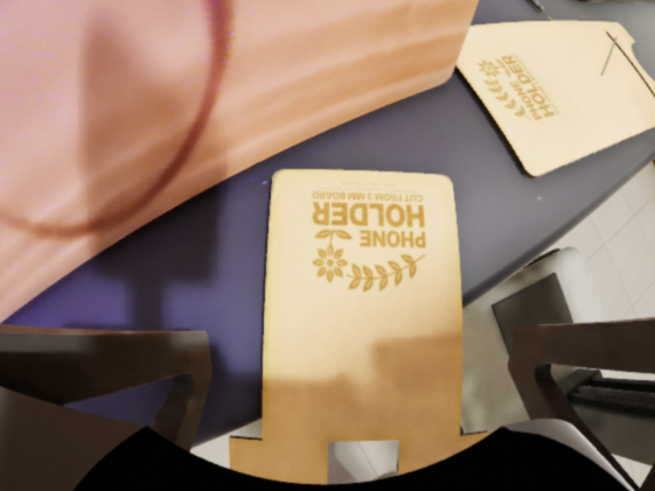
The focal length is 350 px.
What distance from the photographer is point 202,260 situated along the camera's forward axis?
12.0 centimetres

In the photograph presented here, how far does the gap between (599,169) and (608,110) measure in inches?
1.78

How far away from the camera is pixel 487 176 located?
130mm

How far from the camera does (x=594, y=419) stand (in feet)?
1.480

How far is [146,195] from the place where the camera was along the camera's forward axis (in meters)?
0.109

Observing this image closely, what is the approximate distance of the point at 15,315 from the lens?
0.367 feet

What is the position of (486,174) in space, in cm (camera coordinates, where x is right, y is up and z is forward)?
(6.5, 2.9, 13.0)

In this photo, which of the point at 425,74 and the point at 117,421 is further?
the point at 425,74

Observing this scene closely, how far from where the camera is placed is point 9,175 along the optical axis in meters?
0.065

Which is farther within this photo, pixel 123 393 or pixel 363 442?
pixel 363 442

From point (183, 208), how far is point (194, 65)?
0.202 ft

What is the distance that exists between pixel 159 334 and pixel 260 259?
60 millimetres

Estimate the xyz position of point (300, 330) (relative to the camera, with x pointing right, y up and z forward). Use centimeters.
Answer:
(-0.9, -2.8, 11.1)

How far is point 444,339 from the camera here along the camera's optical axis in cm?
11.1

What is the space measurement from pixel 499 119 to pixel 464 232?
5.7 cm

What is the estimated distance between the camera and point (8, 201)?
0.071 m

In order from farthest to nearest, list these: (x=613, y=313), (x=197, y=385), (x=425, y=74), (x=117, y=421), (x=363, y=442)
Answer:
(x=613, y=313)
(x=363, y=442)
(x=425, y=74)
(x=197, y=385)
(x=117, y=421)
